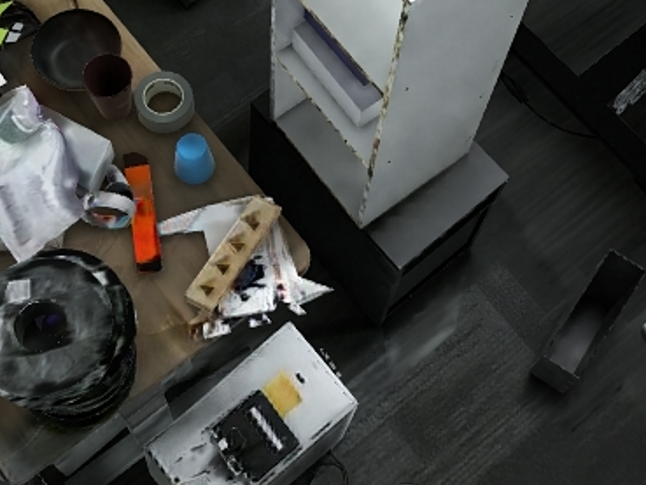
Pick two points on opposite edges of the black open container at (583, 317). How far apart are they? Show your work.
Actual size ≈ 10.6 cm
Edges: (567, 307), (607, 333)
Size in pixels = √((607 − 567)² + (333 − 307)²) = 48 px
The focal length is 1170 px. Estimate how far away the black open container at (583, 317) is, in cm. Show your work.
Distance from the camera = focal length × actual size / size in pixels = 1170 × 10.6 / 48 = 258.4 cm
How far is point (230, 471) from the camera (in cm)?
227.7
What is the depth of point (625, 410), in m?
2.747
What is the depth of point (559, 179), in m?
2.992
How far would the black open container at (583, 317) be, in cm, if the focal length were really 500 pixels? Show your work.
Distance from the camera = focal length × actual size / size in pixels = 500 × 10.6 / 48 = 110.4 cm
